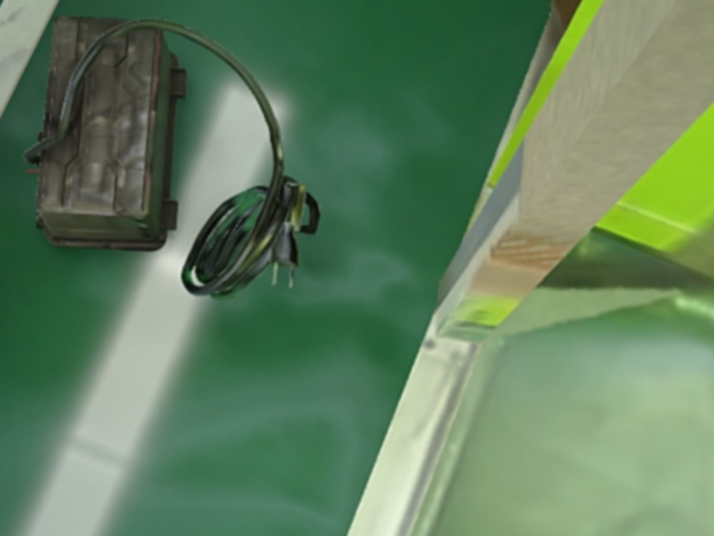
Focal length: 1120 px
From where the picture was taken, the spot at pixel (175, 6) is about 976 millimeters away.
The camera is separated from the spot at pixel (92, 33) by 878 millimeters.
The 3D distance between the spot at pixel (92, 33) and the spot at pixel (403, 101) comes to 267 millimeters.
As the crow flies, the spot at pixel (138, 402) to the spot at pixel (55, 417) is 67 millimeters.
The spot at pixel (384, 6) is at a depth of 990 millimeters.
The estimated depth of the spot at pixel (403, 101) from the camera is 971 millimeters.
